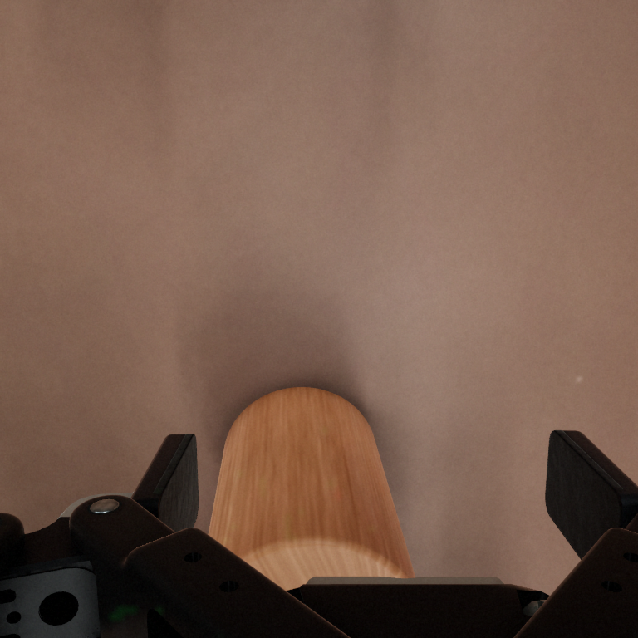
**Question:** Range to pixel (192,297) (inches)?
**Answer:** 12.1 inches

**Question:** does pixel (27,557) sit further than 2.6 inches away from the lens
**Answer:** yep

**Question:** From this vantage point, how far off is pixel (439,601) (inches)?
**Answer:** 3.5 inches

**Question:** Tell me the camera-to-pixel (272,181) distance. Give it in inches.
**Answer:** 11.6 inches

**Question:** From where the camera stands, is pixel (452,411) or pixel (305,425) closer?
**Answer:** pixel (305,425)

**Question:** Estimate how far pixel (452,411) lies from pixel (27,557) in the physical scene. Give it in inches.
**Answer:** 10.2 inches

